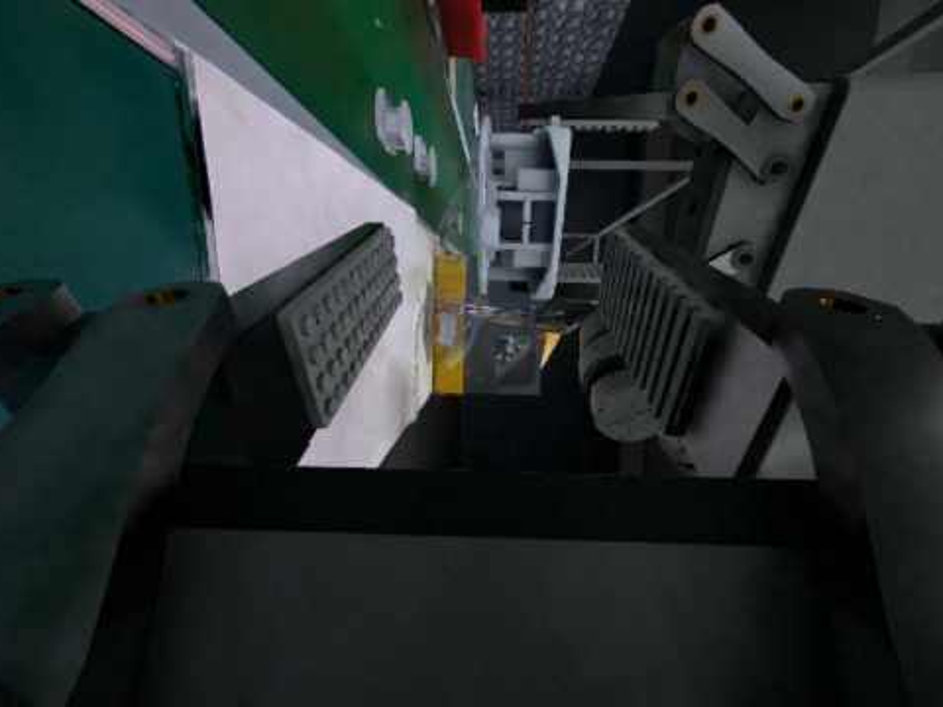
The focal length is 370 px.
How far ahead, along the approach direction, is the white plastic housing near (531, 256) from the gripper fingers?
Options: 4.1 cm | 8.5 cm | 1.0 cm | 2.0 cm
4.1 cm
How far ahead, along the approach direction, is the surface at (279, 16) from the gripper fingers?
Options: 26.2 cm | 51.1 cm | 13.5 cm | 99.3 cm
26.2 cm
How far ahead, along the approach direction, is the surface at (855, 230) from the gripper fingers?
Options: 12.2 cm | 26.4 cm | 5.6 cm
5.6 cm
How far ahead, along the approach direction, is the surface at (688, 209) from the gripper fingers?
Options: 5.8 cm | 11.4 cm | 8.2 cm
8.2 cm
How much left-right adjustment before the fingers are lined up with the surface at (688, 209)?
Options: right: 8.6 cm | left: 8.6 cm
right: 8.6 cm
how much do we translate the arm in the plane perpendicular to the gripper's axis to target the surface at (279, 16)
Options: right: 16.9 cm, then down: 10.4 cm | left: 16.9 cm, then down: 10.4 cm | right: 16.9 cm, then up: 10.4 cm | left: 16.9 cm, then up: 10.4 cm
left: 16.9 cm, then up: 10.4 cm
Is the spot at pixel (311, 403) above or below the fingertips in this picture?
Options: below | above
below
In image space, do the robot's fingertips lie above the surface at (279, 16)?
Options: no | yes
no
